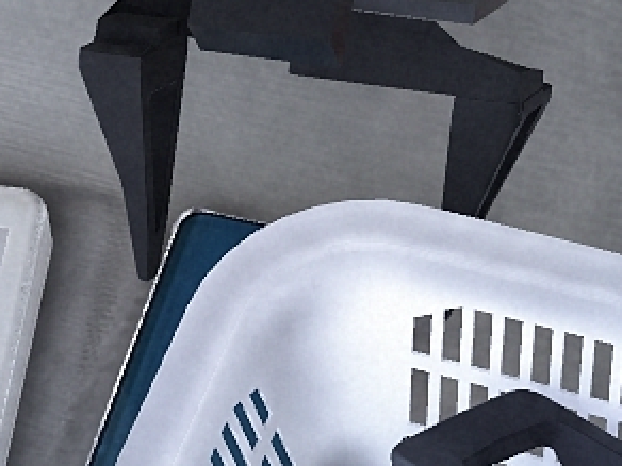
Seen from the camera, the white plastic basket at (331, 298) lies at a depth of 1.59 m.
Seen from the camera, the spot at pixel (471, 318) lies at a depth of 1.58 m.
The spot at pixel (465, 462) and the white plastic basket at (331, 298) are 0.07 m apart.
